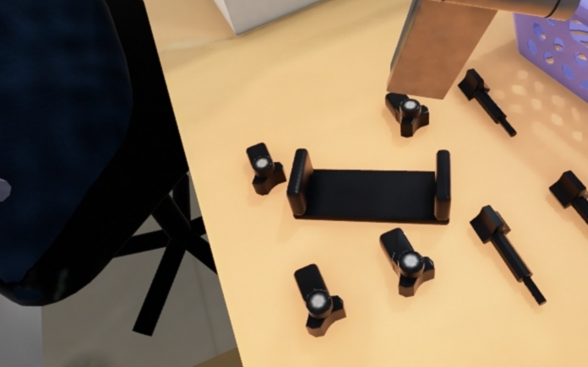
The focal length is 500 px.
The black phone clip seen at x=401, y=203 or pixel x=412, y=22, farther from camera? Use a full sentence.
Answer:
Given the black phone clip seen at x=401, y=203 and pixel x=412, y=22, the farther one from the lens is the black phone clip seen at x=401, y=203.
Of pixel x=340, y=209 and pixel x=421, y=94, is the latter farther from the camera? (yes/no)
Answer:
no
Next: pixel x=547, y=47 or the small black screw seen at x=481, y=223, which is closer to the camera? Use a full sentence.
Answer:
Of pixel x=547, y=47 and the small black screw seen at x=481, y=223, the lower depth value goes to the small black screw seen at x=481, y=223.
